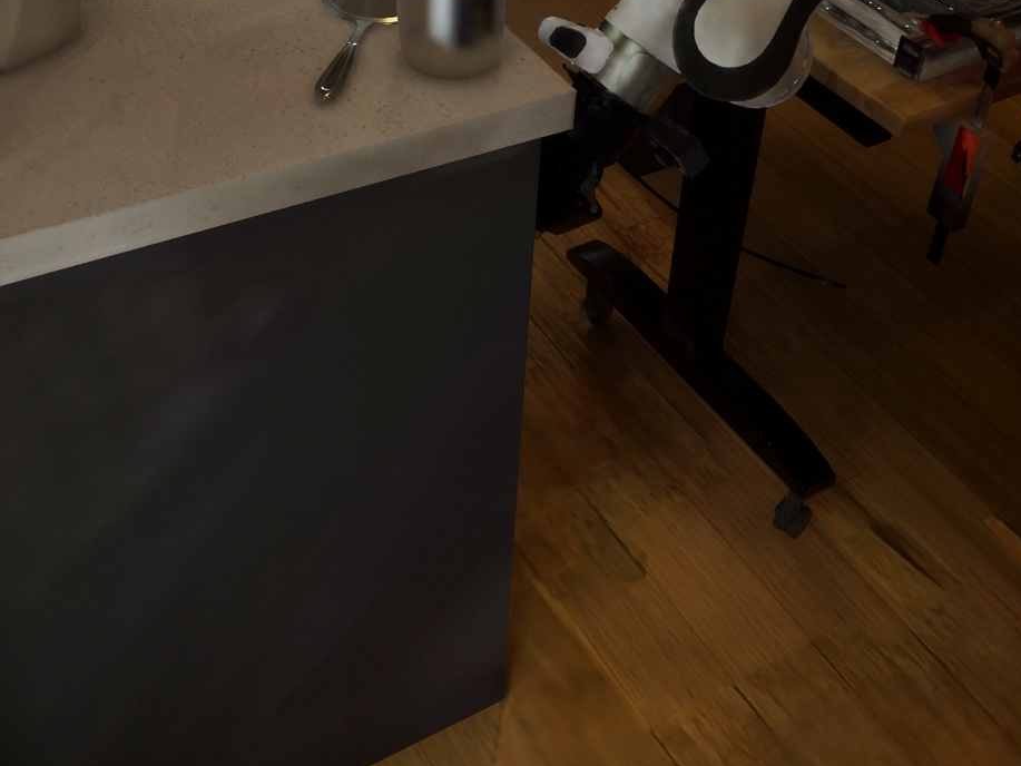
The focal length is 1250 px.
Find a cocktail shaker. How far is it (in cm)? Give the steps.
Position in the image: (460, 11)
Endpoints: (397, 15), (504, 15)
Apparent span = 504 − 397 = 107 px
Actual span ≈ 8.3 cm
Distance = focal length × actual span ÷ apparent span = 1250 × 8.3 ÷ 107 = 97.0 cm
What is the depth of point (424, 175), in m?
0.996
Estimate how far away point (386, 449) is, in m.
1.185
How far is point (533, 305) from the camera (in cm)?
220.8
